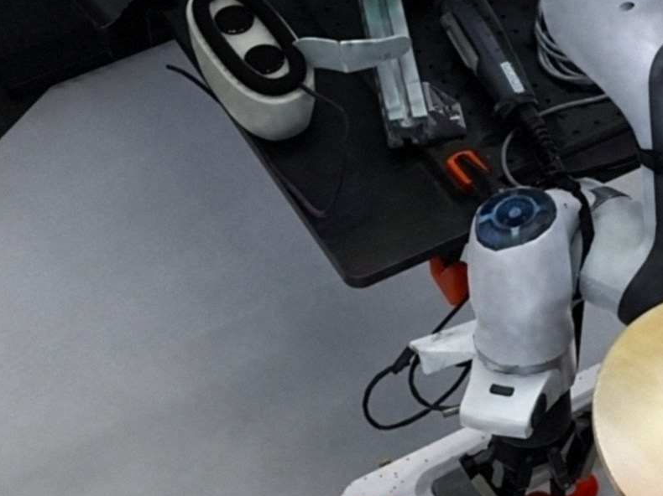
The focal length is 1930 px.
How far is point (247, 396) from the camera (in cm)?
260.1
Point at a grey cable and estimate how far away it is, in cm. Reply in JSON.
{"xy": [585, 80], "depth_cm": 192.0}
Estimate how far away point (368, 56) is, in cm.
180.1
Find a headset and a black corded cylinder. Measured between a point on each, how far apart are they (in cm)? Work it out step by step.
Headset: pixel (253, 49), depth ≈ 187.5 cm
Black corded cylinder: pixel (501, 64), depth ≈ 188.7 cm
Offset across the image ≈ 24.1 cm
Depth offset = 188.7 − 187.5 = 1.2 cm
Straight-line distance = √(offset across the image² + depth offset²) = √(24.1² + 1.2²) = 24.1 cm
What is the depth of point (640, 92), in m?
1.506
